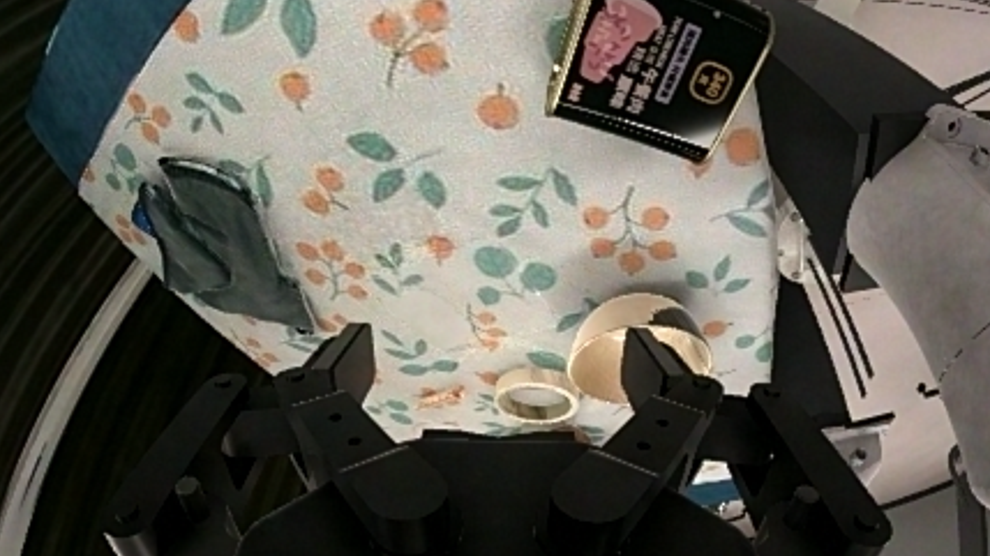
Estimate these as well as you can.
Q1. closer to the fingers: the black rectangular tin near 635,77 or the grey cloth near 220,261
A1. Nearer: the black rectangular tin

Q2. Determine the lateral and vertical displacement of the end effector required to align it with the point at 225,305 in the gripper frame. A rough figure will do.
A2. Move 29 cm left and 7 cm down.

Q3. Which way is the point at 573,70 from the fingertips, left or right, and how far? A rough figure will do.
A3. Probably 3 cm right.

